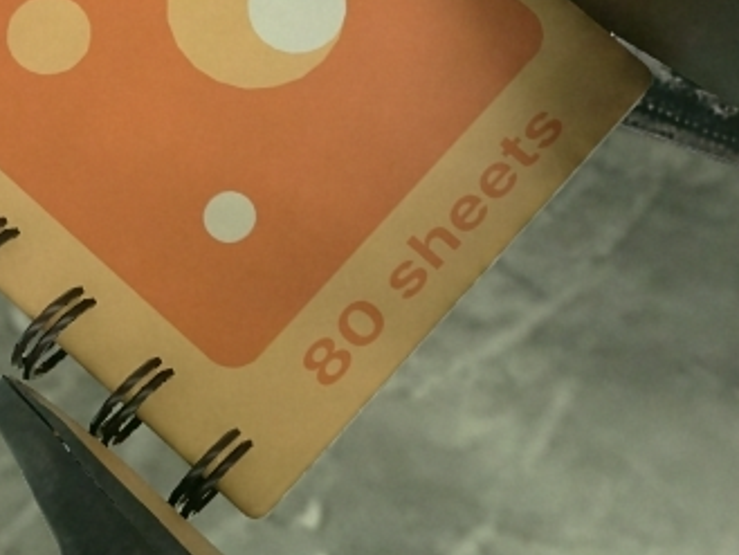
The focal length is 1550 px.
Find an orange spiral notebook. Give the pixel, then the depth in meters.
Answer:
(207,176), 0.187 meters

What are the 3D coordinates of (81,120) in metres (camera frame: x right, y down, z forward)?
(-0.035, -0.019, 0.188)

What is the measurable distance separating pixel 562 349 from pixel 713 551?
0.05 m

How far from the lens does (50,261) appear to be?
18.5cm

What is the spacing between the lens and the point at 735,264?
1.070 ft

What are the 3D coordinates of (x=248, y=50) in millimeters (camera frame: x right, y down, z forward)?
(-15, -28, 190)

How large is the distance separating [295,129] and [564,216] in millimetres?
147

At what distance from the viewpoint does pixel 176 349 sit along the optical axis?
0.601 ft

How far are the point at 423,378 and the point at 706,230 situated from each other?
0.07m

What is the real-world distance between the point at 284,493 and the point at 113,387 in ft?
0.08

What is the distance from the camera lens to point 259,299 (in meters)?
0.18

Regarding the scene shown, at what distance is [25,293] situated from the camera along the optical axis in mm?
184

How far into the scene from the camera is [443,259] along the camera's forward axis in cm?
18.6

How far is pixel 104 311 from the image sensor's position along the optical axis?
0.18 metres

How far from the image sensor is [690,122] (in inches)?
12.93
